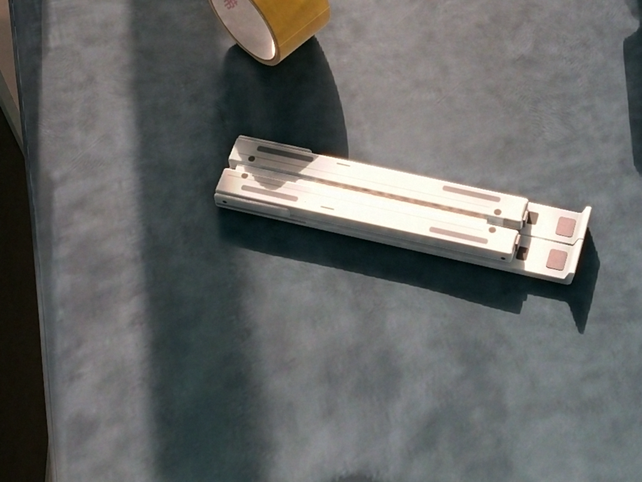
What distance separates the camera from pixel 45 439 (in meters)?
1.73

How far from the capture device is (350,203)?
106.8cm

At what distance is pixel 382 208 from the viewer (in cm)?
106.4

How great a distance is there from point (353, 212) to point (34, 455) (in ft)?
2.51

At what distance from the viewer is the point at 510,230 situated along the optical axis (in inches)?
41.15

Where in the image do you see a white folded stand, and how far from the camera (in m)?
(451,213), 1.060 m

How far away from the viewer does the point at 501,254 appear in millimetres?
1036

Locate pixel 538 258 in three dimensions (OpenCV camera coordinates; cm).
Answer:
(15.8, 1.2, 104.4)

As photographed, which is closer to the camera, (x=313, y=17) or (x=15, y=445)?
(x=313, y=17)

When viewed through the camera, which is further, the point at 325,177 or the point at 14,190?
the point at 14,190

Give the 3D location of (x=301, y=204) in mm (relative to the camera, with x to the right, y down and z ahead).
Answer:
(-15, -27, 1071)

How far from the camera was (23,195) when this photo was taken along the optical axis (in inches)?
66.85

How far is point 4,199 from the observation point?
1619 millimetres

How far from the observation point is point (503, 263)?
1.04 metres

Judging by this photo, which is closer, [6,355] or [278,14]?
[278,14]

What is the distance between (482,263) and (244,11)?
30.0 cm

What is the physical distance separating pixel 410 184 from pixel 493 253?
8.4 centimetres

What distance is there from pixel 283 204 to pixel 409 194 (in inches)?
3.68
